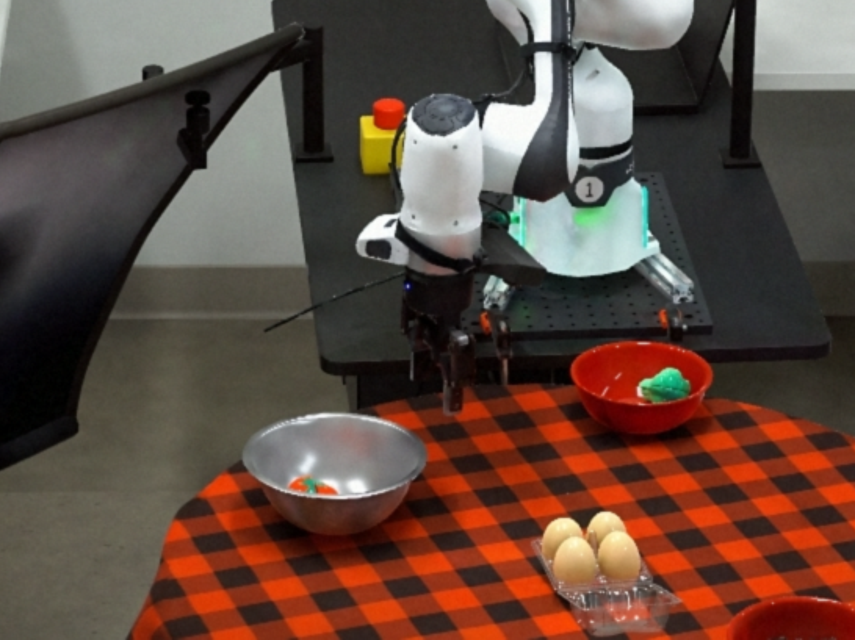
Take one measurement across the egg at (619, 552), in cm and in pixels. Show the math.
Actual span ≈ 4.9 cm
Opposite edges: (619, 532), (619, 578)
Span in the image = 578 − 532 = 46 px
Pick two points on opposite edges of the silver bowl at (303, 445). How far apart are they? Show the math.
Actual span ≈ 17.7 cm
Opposite edges: (252, 474), (418, 474)
Span in the image = 418 − 252 = 166 px
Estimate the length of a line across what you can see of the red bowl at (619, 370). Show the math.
Actual span ≈ 14.9 cm
Opposite edges: (576, 387), (707, 387)
Span in the image = 707 − 576 = 131 px
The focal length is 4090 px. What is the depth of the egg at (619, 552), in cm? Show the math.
Distance = focal length × actual span ÷ span in the image = 4090 × 4.9 ÷ 46 = 435.7 cm
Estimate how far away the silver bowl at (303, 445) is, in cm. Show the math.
Distance = focal length × actual span ÷ span in the image = 4090 × 17.7 ÷ 166 = 436.1 cm
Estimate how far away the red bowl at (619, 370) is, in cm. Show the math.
Distance = focal length × actual span ÷ span in the image = 4090 × 14.9 ÷ 131 = 465.2 cm
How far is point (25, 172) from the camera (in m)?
4.712
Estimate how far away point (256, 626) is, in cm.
423.0
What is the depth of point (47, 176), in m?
4.750
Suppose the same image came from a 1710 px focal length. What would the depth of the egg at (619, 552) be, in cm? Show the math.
Distance = focal length × actual span ÷ span in the image = 1710 × 4.9 ÷ 46 = 182.2 cm
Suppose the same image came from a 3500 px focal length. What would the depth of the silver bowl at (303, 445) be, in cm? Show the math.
Distance = focal length × actual span ÷ span in the image = 3500 × 17.7 ÷ 166 = 373.2 cm
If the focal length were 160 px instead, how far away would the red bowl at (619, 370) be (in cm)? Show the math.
Distance = focal length × actual span ÷ span in the image = 160 × 14.9 ÷ 131 = 18.2 cm
